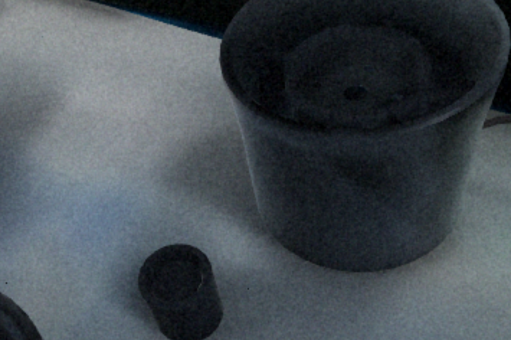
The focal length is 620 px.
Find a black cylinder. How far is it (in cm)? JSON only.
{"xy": [173, 291], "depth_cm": 13.9}
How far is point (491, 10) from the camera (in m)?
0.12
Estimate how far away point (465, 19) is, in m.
0.13
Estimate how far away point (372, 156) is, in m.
0.11
